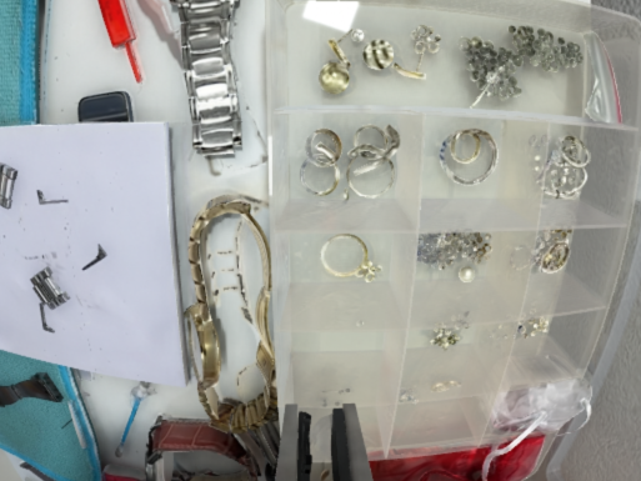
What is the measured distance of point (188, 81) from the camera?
134 millimetres

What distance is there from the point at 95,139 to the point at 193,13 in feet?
0.19

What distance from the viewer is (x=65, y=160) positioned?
0.13m

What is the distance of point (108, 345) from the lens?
16.4 centimetres

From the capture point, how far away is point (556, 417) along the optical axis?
0.492 feet

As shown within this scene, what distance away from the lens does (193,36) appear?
127 millimetres

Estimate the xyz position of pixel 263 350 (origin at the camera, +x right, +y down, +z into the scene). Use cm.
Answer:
(-2.5, 4.9, 17.3)

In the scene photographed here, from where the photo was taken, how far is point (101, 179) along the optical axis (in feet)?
0.45

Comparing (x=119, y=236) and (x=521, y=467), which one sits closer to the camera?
(x=119, y=236)

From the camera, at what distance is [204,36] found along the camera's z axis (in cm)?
12.7

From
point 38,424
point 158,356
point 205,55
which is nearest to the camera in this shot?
point 205,55

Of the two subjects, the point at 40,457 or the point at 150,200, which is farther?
the point at 40,457

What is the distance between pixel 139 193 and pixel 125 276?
37mm

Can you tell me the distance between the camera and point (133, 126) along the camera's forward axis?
0.426ft

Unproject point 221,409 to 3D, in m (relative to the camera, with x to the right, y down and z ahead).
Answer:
(-0.047, 0.084, 0.183)

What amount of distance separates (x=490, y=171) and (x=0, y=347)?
0.26 meters

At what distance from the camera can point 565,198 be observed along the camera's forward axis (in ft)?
0.51

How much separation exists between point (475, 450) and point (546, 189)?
0.12 meters

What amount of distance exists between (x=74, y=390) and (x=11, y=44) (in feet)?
0.58

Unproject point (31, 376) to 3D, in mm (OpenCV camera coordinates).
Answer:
(-160, 82, 178)

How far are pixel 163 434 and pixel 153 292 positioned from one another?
8.5cm

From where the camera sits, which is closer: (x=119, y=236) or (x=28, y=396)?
(x=119, y=236)

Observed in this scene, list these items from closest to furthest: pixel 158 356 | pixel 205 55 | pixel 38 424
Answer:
pixel 205 55 < pixel 158 356 < pixel 38 424
